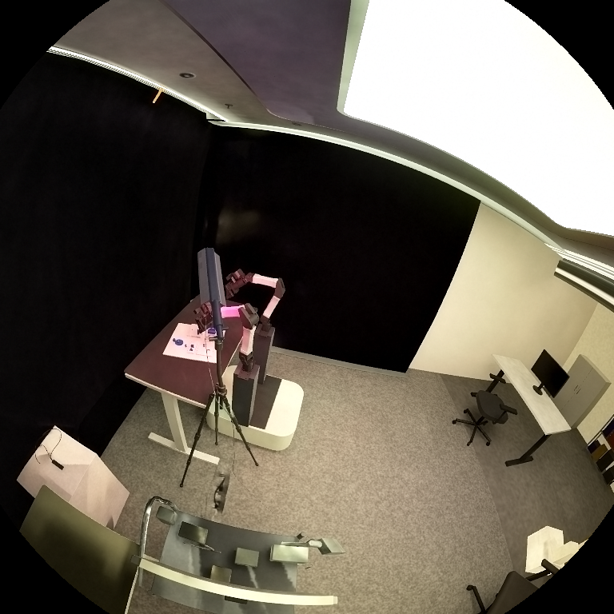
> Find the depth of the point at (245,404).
1.63 metres.
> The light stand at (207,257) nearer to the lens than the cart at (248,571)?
No.
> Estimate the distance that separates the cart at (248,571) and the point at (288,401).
1.56 metres.
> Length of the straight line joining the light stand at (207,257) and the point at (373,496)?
2.21 metres.
